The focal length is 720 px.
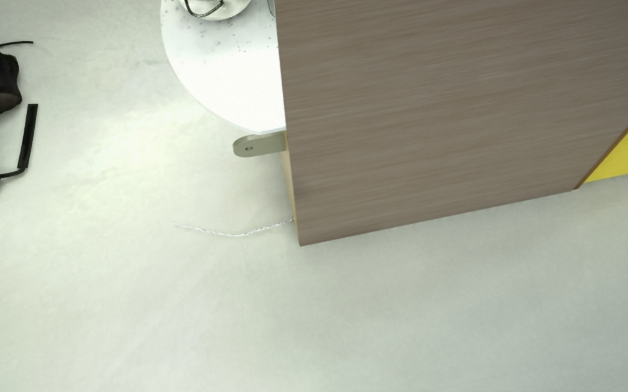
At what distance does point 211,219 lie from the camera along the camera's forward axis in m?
1.575

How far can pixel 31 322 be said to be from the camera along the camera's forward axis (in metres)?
1.498

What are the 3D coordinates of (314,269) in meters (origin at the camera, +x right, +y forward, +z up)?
(0.001, 1.532, -0.155)

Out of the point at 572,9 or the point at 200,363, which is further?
the point at 200,363

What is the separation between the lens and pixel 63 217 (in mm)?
1581

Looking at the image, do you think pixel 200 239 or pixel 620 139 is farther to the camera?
pixel 200 239

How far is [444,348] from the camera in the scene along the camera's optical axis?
146.8 cm

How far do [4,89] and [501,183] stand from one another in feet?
3.618

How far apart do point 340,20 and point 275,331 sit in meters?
0.853

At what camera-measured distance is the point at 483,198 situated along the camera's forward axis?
4.945ft

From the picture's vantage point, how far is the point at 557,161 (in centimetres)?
138.7

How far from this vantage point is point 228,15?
107.3cm

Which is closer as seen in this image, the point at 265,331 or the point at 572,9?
the point at 572,9

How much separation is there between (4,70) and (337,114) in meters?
0.990

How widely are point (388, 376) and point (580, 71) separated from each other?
0.717 meters

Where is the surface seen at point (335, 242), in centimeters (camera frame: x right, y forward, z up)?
(4.6, 155.2, -10.0)

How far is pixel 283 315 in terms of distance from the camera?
58.90 inches
